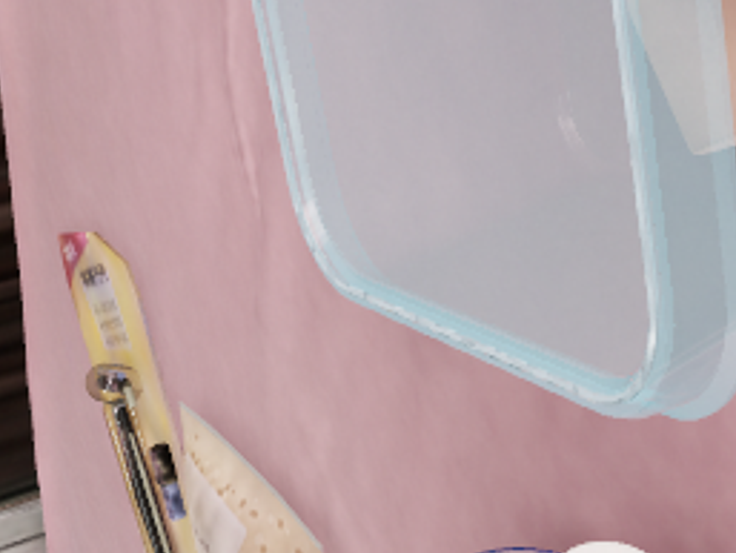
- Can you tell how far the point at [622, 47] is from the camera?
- 6.7 inches
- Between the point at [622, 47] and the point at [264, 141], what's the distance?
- 10.5 inches
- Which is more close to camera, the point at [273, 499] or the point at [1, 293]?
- the point at [273, 499]
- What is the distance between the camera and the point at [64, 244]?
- 26.3 inches
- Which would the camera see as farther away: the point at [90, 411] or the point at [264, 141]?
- the point at [90, 411]
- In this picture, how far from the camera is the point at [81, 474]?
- 31.2 inches
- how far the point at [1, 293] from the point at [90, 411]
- 6.6 inches
